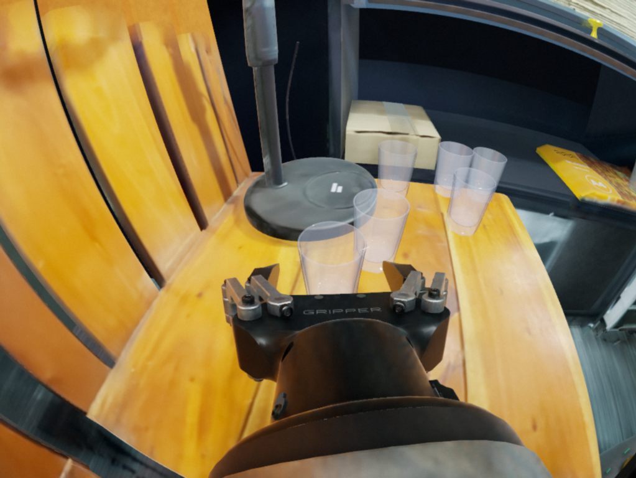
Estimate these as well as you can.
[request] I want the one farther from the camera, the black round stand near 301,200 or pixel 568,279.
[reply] Pixel 568,279
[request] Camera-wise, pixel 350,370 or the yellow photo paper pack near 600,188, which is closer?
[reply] Pixel 350,370
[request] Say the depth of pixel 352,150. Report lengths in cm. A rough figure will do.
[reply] 48 cm
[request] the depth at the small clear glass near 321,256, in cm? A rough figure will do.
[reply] 26 cm
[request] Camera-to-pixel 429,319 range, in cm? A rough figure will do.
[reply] 11 cm
